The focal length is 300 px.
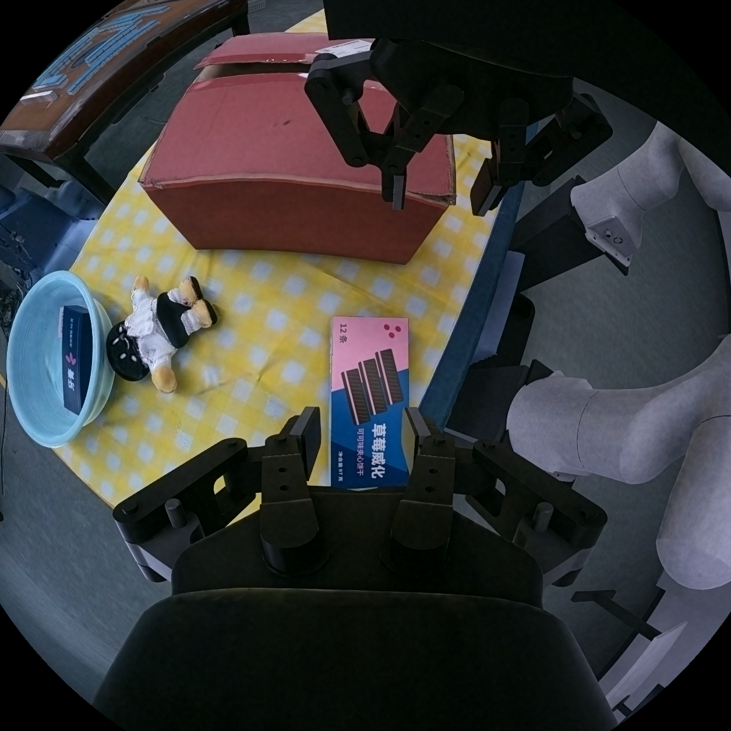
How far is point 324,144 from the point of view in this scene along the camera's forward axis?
0.227 metres

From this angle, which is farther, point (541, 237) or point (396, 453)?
point (541, 237)

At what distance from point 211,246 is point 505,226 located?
48.0cm

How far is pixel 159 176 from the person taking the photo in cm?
21.2

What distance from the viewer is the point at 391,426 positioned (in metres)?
0.369

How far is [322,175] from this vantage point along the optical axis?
0.233 m

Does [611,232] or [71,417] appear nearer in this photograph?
[71,417]

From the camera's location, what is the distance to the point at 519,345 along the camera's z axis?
1146mm

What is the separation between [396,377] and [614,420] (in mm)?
265

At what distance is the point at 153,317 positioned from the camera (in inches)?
12.38

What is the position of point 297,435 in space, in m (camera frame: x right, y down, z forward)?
(-0.027, 0.028, 0.116)

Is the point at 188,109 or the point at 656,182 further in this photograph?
the point at 656,182

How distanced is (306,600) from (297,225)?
363 millimetres

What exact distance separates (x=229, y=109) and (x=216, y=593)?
0.370 meters

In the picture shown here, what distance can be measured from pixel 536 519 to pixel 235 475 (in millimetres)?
100

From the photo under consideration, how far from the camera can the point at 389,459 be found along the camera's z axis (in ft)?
1.208

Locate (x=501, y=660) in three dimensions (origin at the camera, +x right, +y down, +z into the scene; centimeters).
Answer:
(1.1, 2.5, 1.5)

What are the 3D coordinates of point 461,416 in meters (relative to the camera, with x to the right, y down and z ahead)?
(0.192, 0.102, 0.583)

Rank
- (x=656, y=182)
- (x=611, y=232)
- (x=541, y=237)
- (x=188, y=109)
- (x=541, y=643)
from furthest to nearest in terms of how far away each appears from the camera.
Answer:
1. (x=541, y=237)
2. (x=611, y=232)
3. (x=656, y=182)
4. (x=188, y=109)
5. (x=541, y=643)

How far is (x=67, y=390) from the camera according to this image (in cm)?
30.1

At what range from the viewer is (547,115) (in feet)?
0.262

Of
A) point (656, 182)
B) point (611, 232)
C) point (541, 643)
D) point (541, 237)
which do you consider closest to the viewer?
point (541, 643)

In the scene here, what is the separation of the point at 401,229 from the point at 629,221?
0.516 meters
